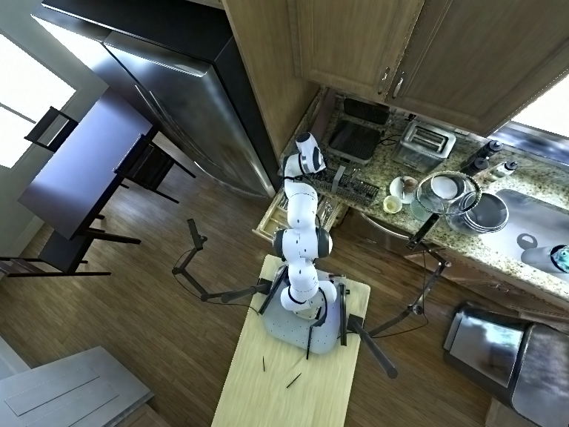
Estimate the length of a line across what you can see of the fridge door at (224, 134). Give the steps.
Real size ≈ 104.5 cm
Endpoints: (147, 42), (274, 194)
Size in pixels = √((274 - 147)² + (194 - 42)²) = 198 px
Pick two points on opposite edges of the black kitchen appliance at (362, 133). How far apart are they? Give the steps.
Real size ≈ 29.4 cm
Endpoints: (336, 124), (379, 139)
Size in pixels = √((379 - 336)² + (139 - 124)²) = 46 px
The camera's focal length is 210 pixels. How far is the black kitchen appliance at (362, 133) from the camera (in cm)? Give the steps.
Distance from the camera = focal length × real size / size in pixels = 210 × 29.4 / 46 = 134.2 cm
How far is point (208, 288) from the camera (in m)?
2.260
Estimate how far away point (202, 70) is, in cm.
64.8
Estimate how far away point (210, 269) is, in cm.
231.1
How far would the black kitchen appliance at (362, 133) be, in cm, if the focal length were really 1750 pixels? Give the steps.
Distance from the camera = focal length × real size / size in pixels = 1750 × 29.4 / 46 = 1118.5 cm
